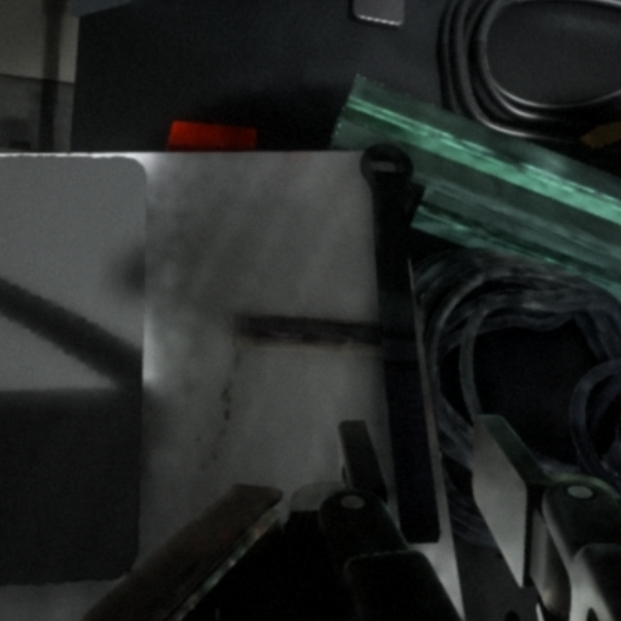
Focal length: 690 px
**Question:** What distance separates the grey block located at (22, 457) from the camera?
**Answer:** 18.8 cm.

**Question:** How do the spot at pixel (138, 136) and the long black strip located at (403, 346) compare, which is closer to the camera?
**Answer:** The long black strip located at (403, 346).

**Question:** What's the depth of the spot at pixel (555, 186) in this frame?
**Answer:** 30.5 cm.

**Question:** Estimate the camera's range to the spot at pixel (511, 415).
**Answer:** 30.0 cm.

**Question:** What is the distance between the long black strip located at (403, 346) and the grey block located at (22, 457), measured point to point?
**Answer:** 12.5 cm.

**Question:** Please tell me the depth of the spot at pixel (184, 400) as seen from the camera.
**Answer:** 22.8 cm.

